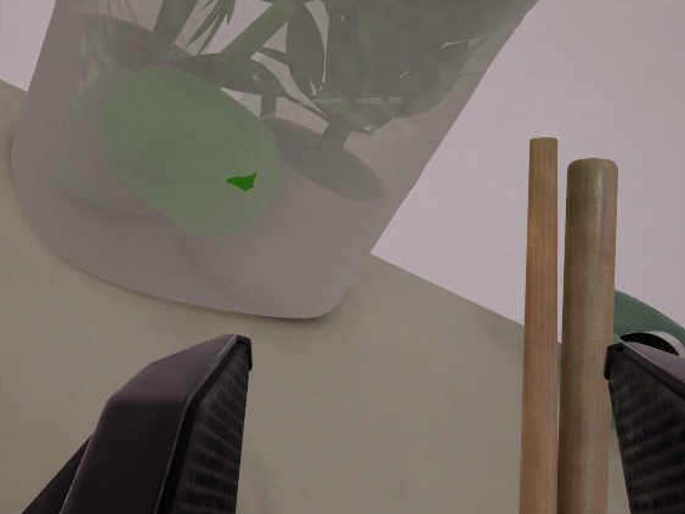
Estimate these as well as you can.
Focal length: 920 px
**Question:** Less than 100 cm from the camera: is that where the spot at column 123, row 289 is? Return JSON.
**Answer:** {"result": true}

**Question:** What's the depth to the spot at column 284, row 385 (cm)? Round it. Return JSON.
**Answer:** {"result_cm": 47}

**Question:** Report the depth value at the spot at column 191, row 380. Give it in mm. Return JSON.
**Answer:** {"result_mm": 81}

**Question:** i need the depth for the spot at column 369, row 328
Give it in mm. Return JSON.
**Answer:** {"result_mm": 577}

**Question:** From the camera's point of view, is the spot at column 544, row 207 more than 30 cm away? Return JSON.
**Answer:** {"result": false}

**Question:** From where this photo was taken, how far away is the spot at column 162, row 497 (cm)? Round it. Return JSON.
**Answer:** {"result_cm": 7}

